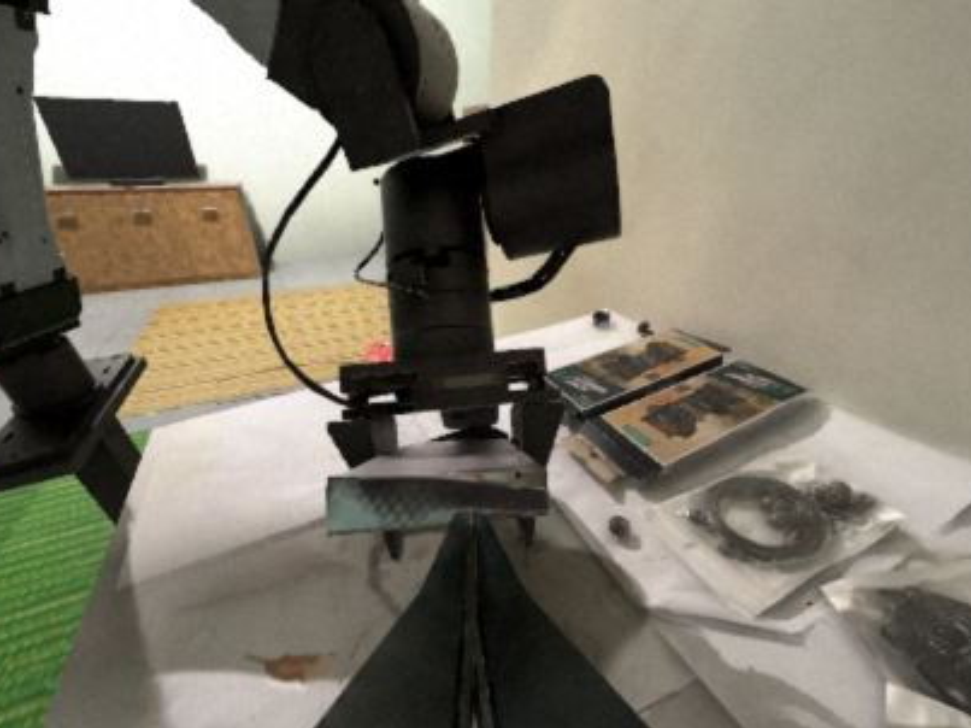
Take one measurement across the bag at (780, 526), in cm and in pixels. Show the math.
Physical span ≈ 8.5 cm
Endpoints: (743, 465), (810, 575)
Span in the image = sqrt((810 - 743)^2 + (575 - 465)^2) = 129 px
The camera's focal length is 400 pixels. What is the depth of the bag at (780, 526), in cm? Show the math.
Distance from the camera = focal length * physical span / span in the image = 400 * 8.5 / 129 = 26.4 cm
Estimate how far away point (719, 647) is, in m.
0.208
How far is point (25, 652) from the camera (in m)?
0.837
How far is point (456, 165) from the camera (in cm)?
21.0
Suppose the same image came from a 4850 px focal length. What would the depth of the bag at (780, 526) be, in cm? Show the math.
Distance from the camera = focal length * physical span / span in the image = 4850 * 8.5 / 129 = 319.6 cm
